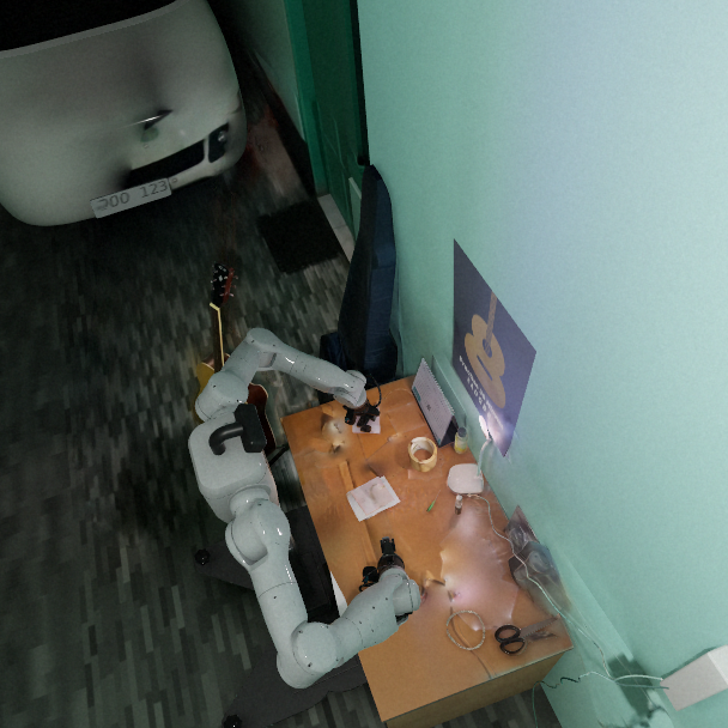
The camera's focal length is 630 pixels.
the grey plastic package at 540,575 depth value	1.79m
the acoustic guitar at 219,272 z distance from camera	2.08m
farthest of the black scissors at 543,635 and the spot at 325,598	the spot at 325,598
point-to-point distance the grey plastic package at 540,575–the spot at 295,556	0.76m
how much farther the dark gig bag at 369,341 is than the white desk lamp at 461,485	0.39m
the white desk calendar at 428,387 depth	2.15m
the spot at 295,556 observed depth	2.06m
